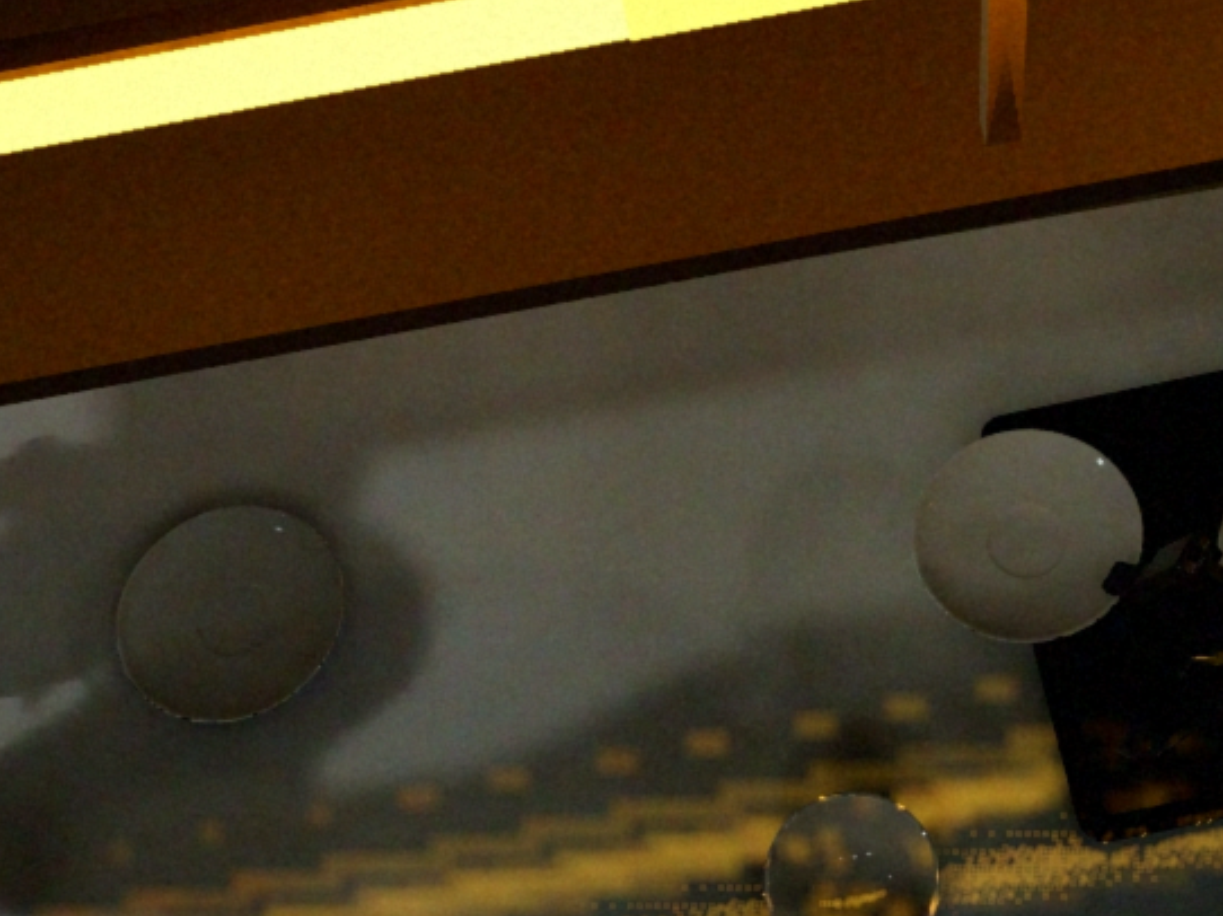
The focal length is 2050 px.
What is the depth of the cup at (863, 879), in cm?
122.8
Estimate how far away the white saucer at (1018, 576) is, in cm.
129.3
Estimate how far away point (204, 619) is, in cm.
139.7
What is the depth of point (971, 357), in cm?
144.6
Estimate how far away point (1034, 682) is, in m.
1.340
